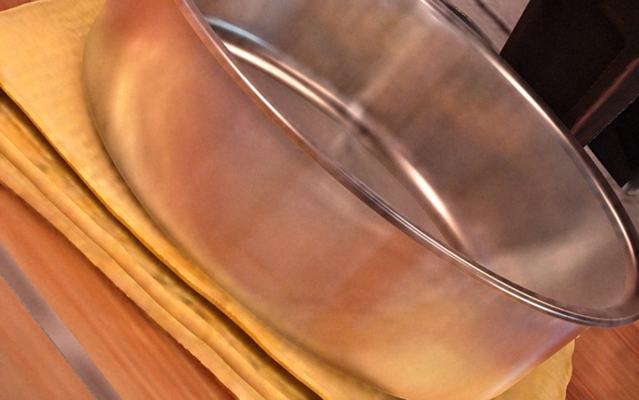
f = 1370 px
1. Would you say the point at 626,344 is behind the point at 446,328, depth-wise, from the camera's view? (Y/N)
Y.
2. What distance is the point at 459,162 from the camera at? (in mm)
Around 255 mm.
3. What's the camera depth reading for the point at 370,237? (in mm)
Around 172 mm.
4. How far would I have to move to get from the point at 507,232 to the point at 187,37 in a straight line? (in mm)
Around 89 mm.
